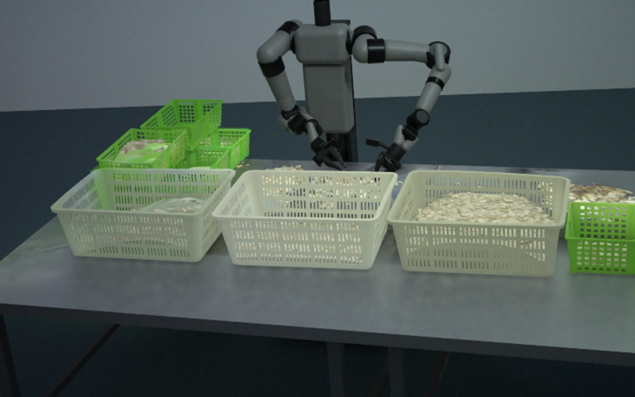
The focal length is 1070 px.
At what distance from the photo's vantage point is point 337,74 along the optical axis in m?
3.946

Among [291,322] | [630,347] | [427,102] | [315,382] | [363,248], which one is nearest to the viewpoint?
[630,347]

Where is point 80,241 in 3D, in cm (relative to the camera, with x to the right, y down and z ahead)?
(-76.4, 13.7, 343.8)

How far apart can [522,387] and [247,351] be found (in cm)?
109.6

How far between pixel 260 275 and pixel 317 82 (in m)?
1.003

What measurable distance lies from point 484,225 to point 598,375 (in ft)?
3.886

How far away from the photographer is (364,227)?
3146 mm

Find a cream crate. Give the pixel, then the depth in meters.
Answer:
(403, 208), 3.270 meters

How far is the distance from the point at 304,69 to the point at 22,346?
5.496ft

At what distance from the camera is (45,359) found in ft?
14.174

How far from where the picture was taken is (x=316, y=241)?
321.1 cm

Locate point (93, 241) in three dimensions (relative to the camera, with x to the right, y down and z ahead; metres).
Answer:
(-0.743, 0.141, 3.529)

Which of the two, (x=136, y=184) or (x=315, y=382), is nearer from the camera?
(x=136, y=184)

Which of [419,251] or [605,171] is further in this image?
[605,171]

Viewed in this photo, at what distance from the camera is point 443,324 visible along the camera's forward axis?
9.500ft

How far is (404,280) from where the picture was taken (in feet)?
10.337

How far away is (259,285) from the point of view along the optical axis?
3.194m

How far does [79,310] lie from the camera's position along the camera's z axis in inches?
123.78

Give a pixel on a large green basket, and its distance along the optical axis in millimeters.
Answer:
[570,231], 3170 millimeters
